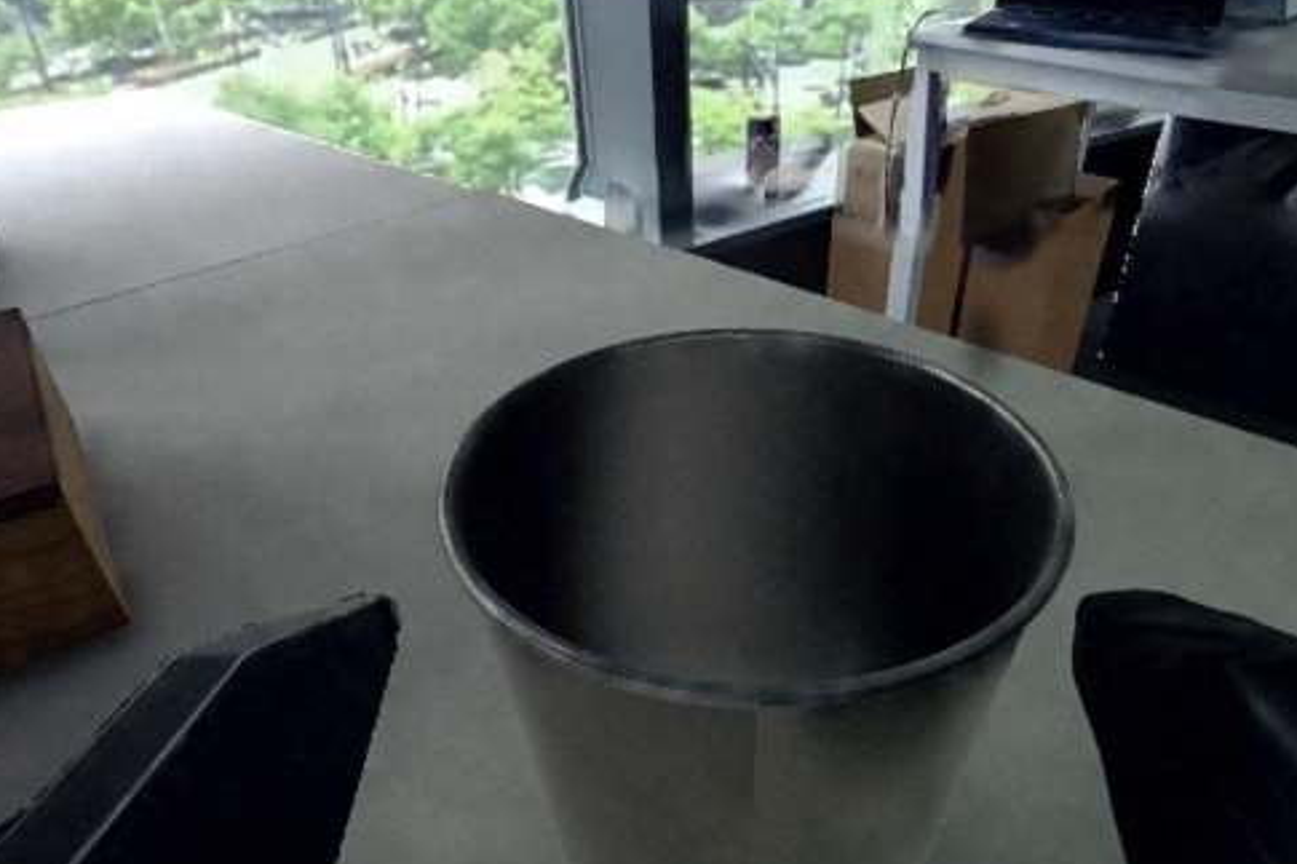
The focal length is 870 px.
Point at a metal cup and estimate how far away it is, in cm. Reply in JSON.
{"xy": [830, 624], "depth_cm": 12.8}
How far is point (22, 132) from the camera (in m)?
0.534
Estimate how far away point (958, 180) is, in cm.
154.1
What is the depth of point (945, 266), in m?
1.634
